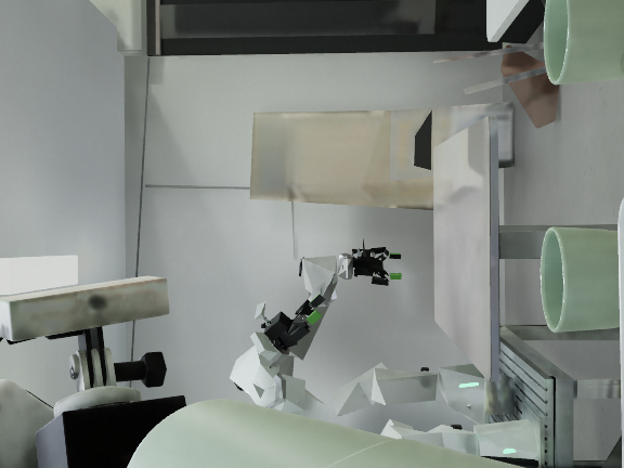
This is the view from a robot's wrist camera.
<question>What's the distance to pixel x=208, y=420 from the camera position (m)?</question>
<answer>0.295 m</answer>
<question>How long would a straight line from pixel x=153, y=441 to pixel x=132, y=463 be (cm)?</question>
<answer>1.1 cm</answer>
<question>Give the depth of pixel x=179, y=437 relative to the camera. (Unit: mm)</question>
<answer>295 mm</answer>
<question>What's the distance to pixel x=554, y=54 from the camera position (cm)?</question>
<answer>82.4 cm</answer>
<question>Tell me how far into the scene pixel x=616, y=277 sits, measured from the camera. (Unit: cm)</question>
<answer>76.9 cm</answer>
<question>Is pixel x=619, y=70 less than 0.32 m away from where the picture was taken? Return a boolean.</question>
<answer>false</answer>
